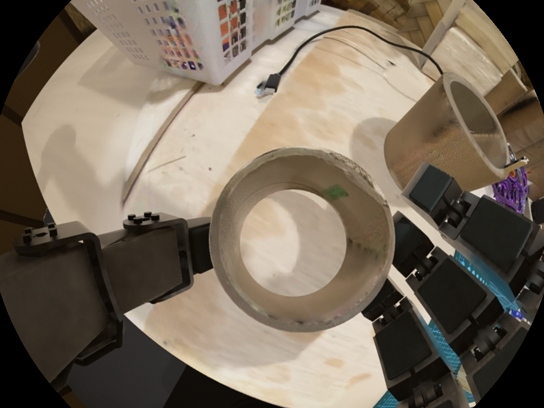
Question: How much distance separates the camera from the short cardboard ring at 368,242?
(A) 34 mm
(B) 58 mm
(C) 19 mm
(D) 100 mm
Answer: (D) 100 mm

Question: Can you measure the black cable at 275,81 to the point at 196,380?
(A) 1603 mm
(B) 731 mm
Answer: (B) 731 mm

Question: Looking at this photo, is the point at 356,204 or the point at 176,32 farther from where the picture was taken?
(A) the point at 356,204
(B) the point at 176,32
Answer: (B) the point at 176,32

